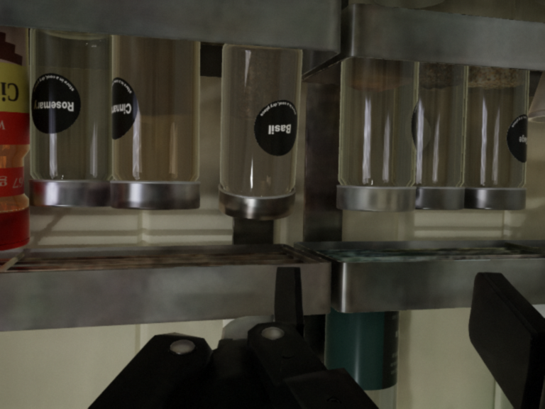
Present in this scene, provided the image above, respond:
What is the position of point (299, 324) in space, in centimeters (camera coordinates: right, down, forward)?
(0.6, 2.7, 12.7)

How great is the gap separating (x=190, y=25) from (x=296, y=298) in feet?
0.509

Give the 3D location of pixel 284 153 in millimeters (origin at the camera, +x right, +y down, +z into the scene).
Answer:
(7, -27, 300)

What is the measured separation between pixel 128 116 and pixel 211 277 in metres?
0.085

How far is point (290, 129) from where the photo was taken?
298 millimetres

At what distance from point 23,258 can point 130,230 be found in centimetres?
6.0

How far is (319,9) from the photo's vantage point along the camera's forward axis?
0.264 metres

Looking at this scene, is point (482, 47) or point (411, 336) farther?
point (411, 336)

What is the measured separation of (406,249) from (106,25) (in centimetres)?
23.0

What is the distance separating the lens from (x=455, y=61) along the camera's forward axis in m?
0.283

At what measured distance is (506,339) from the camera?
0.458ft

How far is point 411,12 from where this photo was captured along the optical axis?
27.5 centimetres

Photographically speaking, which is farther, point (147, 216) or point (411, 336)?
point (411, 336)

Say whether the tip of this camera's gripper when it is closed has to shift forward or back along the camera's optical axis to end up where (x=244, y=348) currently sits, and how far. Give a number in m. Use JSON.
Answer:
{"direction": "back", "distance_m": 0.045}

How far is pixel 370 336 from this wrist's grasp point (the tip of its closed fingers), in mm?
160

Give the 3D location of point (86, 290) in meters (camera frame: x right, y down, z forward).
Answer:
(-0.081, 0.038, 0.245)

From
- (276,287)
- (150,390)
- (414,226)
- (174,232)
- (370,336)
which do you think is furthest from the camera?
(414,226)

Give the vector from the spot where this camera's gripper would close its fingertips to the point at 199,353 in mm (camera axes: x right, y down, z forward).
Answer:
(-47, 2, -57)

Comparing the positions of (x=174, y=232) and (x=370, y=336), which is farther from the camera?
(x=174, y=232)

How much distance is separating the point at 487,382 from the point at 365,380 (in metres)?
0.132

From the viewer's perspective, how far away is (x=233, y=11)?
253mm

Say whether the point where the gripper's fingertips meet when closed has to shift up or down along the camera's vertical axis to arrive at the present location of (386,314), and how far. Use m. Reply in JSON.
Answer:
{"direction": "down", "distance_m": 0.035}

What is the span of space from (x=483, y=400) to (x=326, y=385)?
35.5cm

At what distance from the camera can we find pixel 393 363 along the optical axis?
0.326 metres

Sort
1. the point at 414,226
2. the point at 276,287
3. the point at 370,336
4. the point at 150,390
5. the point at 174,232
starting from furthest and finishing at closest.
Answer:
the point at 414,226, the point at 174,232, the point at 370,336, the point at 276,287, the point at 150,390

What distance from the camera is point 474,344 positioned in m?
0.161

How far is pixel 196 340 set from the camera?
115mm
